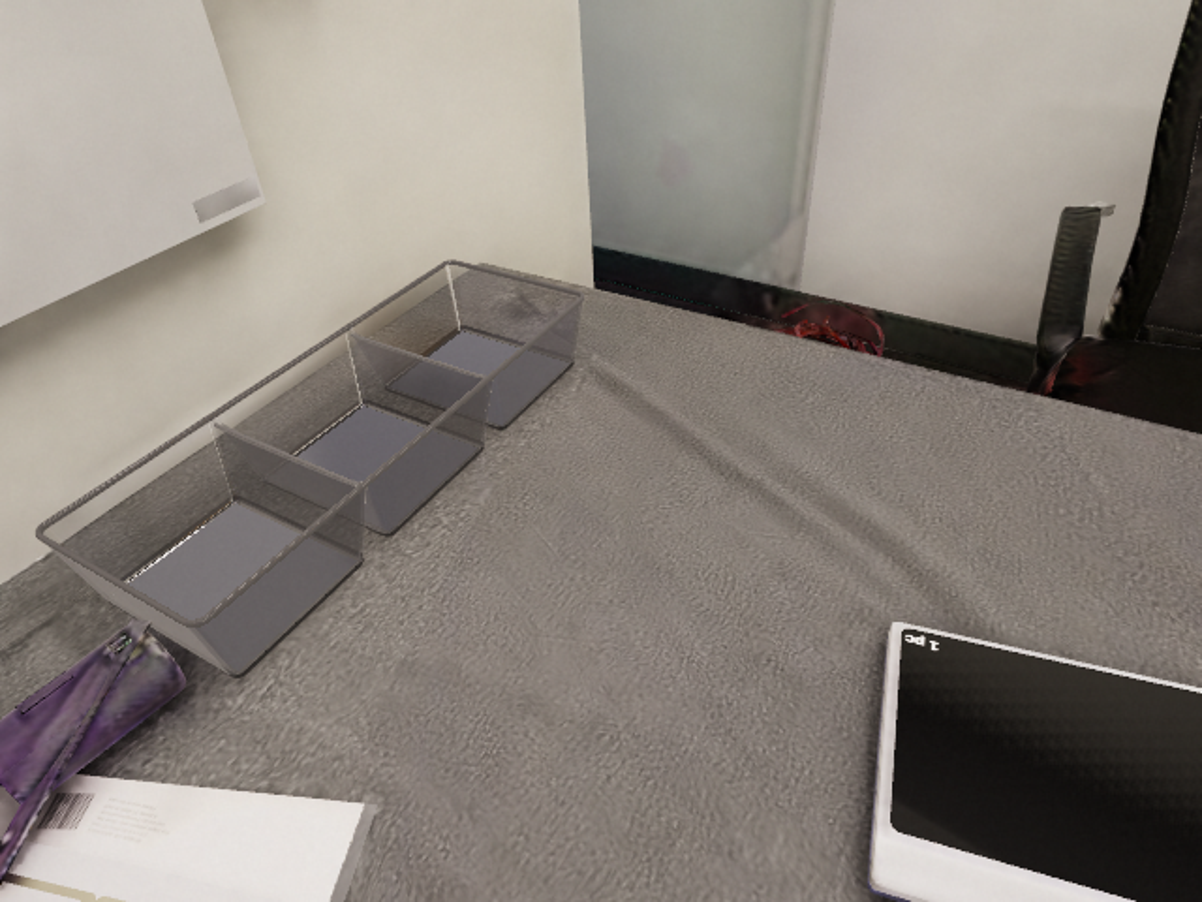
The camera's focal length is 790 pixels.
Judging from the image, how far is the purple umbrella at (38, 767) from the clear compartment tray at (421, 408)?
A. 16 centimeters B. 5 centimeters C. 9 centimeters D. 28 centimeters
Answer: D. 28 centimeters
Give me the longest visible dimension of the clear compartment tray at (421, 408).
A. 32 centimeters B. 54 centimeters
Answer: A. 32 centimeters
Checking: how far is the purple umbrella at (38, 767) from my camera right now?
A. 33 centimeters B. 17 centimeters
Answer: A. 33 centimeters
